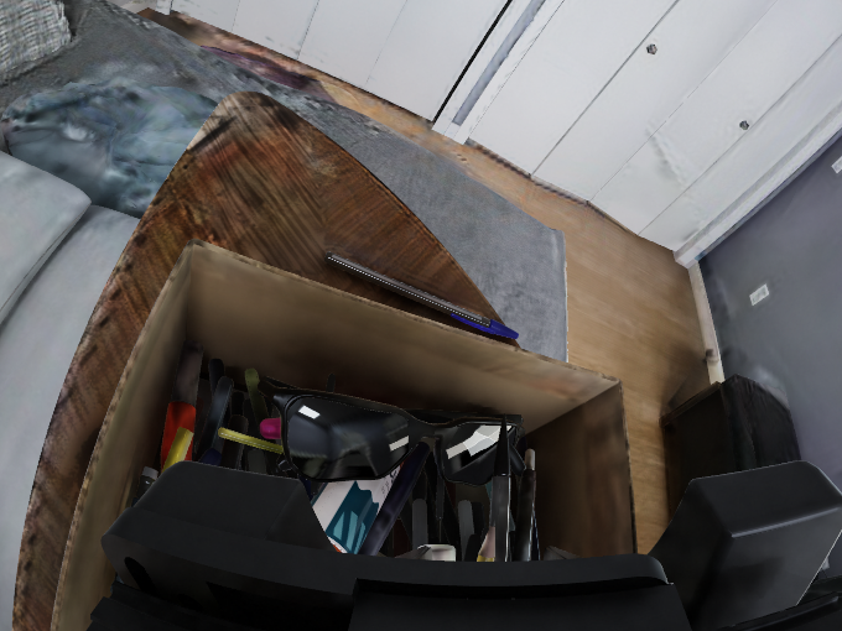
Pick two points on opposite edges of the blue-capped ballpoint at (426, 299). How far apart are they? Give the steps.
Real size ≈ 12.2 cm
Edges: (325, 256), (488, 325)
Apparent size = √((488 - 325)² + (325 - 256)²) = 177 px
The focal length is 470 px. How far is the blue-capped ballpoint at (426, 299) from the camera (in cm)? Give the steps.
Distance from the camera = focal length · real size / apparent size = 470 · 12.2 / 177 = 32.4 cm
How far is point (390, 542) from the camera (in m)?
0.211
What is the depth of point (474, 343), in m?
0.188
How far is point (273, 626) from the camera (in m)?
0.037
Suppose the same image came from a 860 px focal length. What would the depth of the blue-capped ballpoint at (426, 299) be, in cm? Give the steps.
Distance from the camera = focal length · real size / apparent size = 860 · 12.2 / 177 = 59.3 cm
